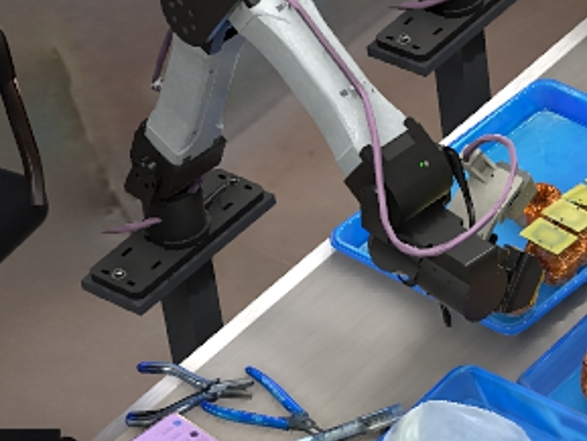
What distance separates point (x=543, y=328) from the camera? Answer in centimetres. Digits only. 301
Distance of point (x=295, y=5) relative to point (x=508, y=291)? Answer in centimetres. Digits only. 35
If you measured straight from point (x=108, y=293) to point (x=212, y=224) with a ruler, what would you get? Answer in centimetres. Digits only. 13
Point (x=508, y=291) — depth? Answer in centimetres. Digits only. 292
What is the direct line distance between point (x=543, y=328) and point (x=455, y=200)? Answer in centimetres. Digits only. 17
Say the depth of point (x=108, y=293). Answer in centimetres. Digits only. 312
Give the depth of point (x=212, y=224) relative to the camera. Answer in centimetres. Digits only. 317
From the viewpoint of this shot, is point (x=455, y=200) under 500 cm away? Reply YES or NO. YES
